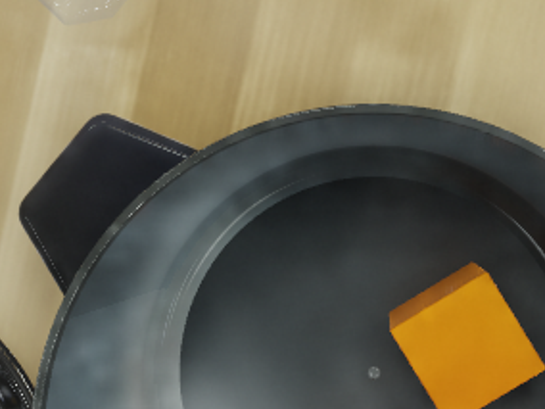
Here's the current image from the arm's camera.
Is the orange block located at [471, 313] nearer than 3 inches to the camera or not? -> no
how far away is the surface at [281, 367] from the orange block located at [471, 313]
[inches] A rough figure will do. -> approx 2 inches
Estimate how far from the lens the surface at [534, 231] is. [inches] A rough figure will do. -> It's about 7 inches away.
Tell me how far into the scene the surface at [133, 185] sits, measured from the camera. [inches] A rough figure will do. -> Its depth is about 6 inches.
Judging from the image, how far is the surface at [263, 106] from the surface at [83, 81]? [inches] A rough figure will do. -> Roughly 2 inches.
